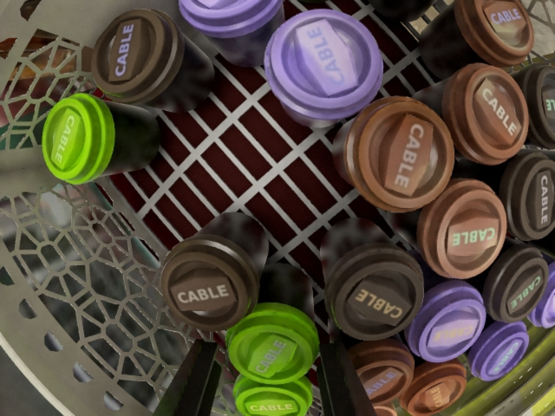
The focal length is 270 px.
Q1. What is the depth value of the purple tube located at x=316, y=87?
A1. 0.099m

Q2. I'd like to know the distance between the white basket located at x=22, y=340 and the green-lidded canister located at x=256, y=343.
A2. 0.113m

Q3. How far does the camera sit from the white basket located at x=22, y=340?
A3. 0.067m

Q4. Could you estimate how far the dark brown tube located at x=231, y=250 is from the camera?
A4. 0.121m

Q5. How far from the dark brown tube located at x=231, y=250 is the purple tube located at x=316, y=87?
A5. 0.079m

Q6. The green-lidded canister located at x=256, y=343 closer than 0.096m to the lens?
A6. No

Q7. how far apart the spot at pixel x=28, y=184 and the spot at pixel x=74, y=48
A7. 0.087m

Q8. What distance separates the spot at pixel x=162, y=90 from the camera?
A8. 0.115m

